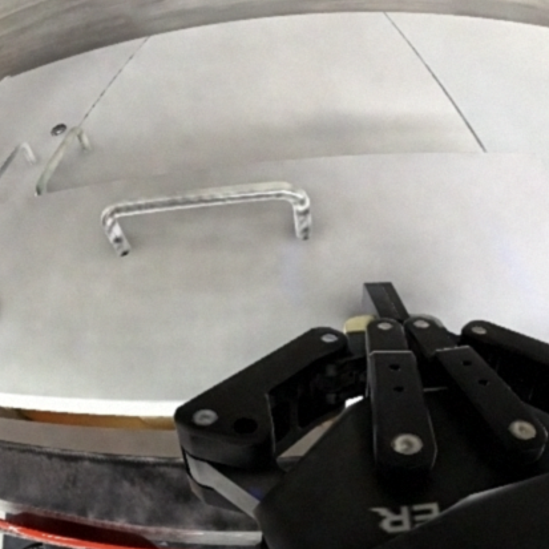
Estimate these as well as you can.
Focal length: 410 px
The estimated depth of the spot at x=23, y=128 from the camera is 49 cm.
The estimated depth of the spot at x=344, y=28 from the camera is 57 cm.
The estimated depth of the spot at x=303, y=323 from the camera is 18 cm.
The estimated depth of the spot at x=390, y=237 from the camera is 20 cm.
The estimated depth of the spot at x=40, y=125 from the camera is 48 cm.
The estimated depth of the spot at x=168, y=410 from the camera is 17 cm.
